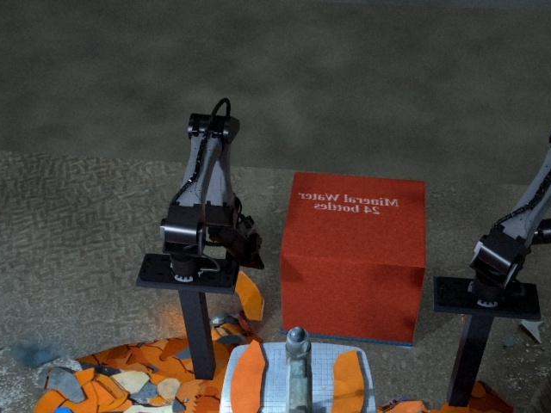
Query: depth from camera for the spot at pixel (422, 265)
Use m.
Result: 1.69
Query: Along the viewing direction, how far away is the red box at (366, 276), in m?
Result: 1.74
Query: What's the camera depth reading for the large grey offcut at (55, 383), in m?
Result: 1.85
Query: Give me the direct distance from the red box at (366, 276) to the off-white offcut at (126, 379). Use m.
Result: 0.66
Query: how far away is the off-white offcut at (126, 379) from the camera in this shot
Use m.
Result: 1.84
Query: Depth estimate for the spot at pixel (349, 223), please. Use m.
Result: 1.80
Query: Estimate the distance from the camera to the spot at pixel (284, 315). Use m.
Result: 1.89
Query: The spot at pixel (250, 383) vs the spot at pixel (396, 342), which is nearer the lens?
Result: spot at pixel (250, 383)
